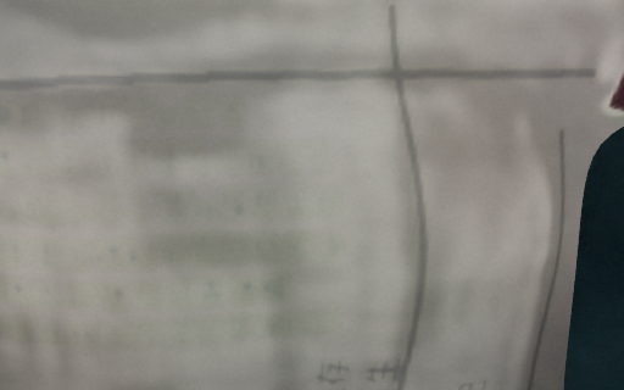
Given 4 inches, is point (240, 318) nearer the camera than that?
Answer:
yep
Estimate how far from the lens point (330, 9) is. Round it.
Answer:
roughly 3 inches
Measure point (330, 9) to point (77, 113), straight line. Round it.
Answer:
roughly 1 inch
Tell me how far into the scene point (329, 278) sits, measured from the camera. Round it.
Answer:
roughly 3 inches
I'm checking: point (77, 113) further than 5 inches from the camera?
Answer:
nope
